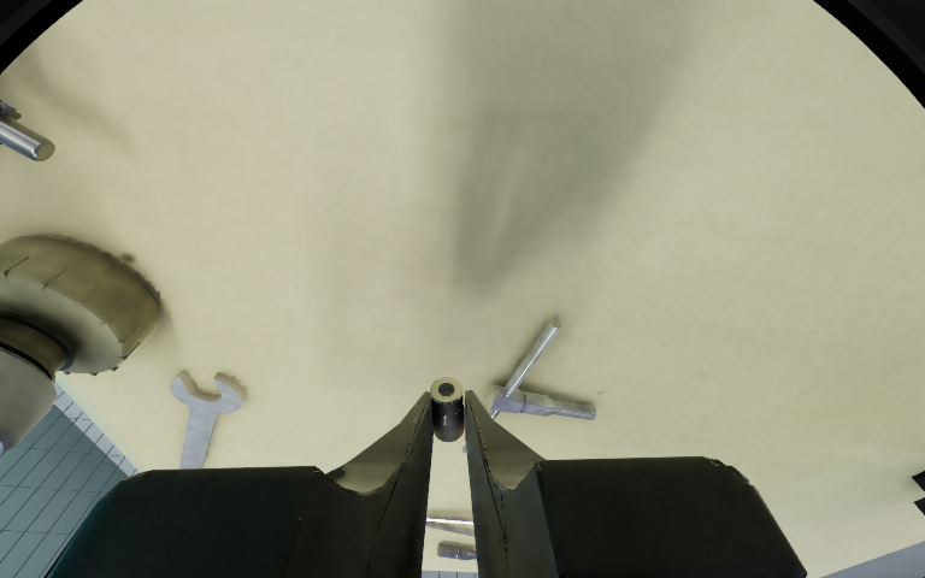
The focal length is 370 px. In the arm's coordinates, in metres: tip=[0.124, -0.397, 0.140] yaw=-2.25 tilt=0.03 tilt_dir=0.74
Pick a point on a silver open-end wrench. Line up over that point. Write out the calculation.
Silver open-end wrench: at (198, 422)
Where the gripper would land: (450, 310)
Gap right in the picture: about -0.161 m
Gap up in the picture: about -0.090 m
Picture right, in the arm's axes = (cos(yaw), sin(yaw)) = (cos(-2.25), sin(-2.25)) = (-0.628, -0.778)
Picture up, in the arm's axes = (-sin(yaw), cos(yaw)) = (0.778, -0.628)
Move = gap right * picture right + gap up * picture up = -0.161 * (-0.628, -0.778) + (-0.090) * (0.778, -0.628) = (0.031, 0.182) m
Target = tip + move = (0.124, -0.397) + (0.031, 0.182) = (0.155, -0.215) m
Distance to move = sqrt(0.031^2 + 0.182^2) = 0.185 m
Lined up before moving (within 0.02 m)? 0.185 >= 0.02, so no
